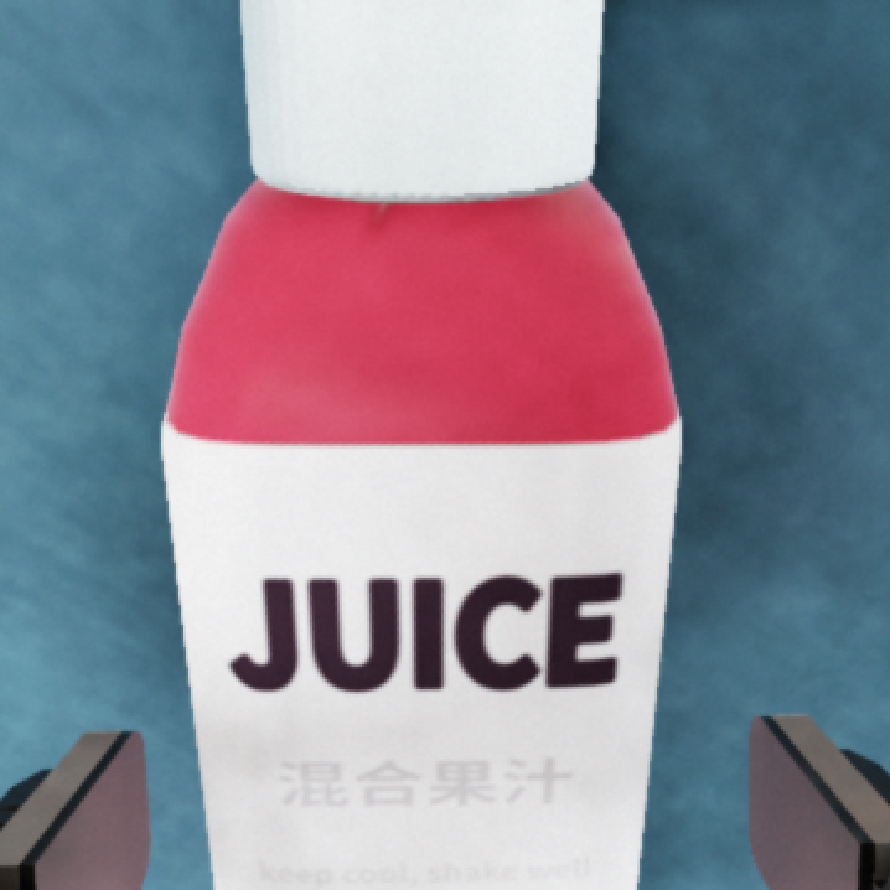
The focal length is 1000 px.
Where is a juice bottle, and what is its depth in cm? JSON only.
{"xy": [440, 365], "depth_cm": 9.8}
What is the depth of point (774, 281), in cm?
15.2
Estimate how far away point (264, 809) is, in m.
0.117
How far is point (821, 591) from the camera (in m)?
0.174
